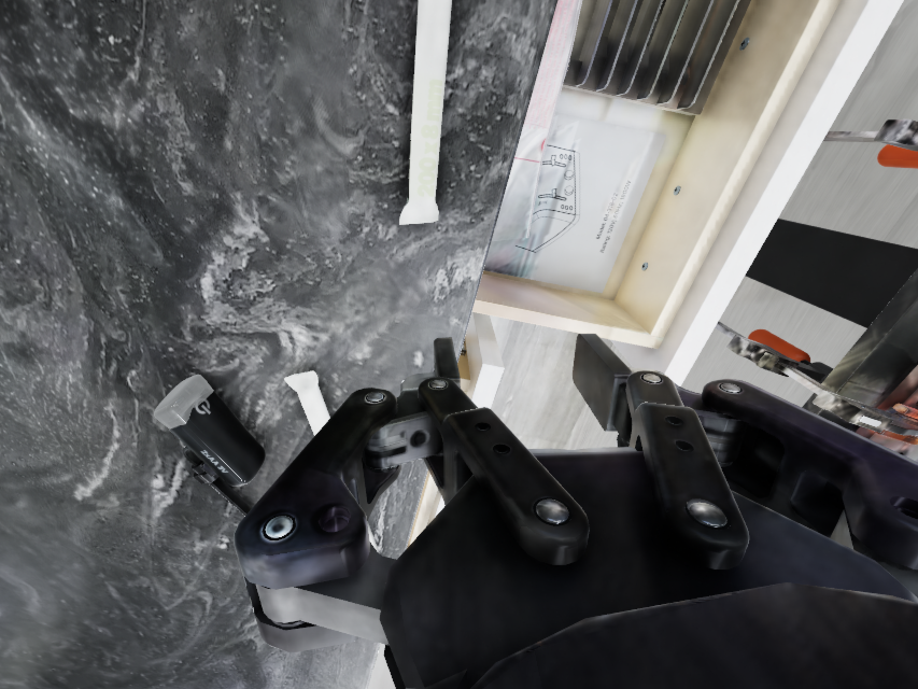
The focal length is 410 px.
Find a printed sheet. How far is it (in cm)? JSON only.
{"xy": [584, 242], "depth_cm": 38.8}
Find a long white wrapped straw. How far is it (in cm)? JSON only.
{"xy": [311, 390], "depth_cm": 28.4}
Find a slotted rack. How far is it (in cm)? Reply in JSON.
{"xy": [624, 72], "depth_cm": 31.4}
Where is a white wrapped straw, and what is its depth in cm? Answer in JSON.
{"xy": [429, 136], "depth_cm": 20.9}
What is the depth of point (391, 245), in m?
0.25
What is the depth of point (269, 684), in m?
0.49
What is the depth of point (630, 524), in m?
0.07
